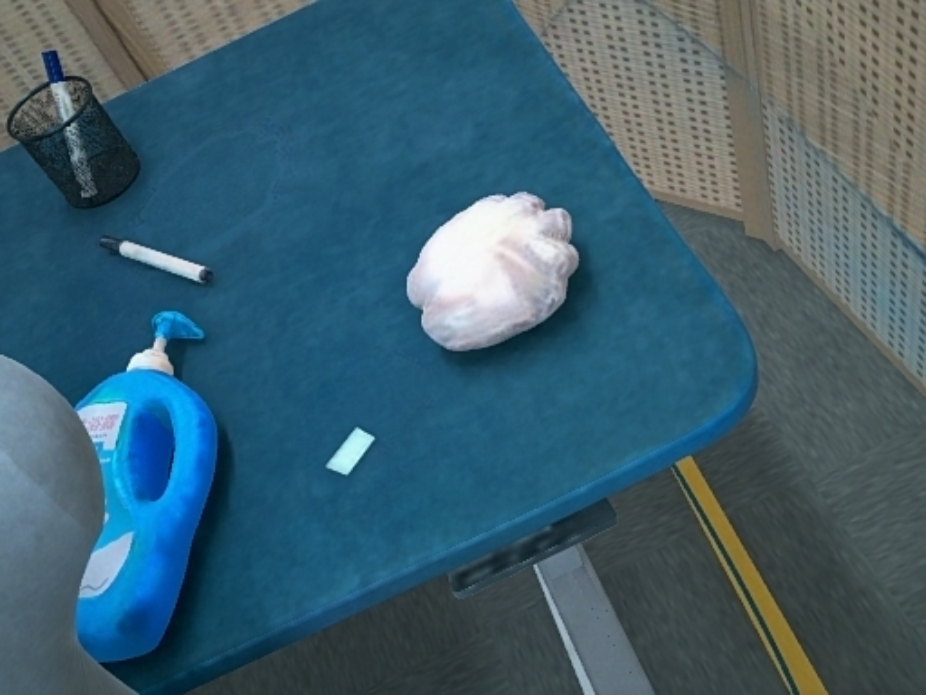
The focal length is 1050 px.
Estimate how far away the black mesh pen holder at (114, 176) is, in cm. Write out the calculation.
Actual size ≈ 8.3 cm
Edge pixels: (43, 171), (108, 114)
Size in pixels = √((108 - 43)² + (171 - 114)²) = 86 px
Depth = focal length · actual size / size in pixels = 1050 · 8.3 / 86 = 101.3 cm
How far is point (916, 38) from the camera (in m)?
1.068
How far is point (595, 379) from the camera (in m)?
0.754
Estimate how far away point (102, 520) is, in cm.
38.3
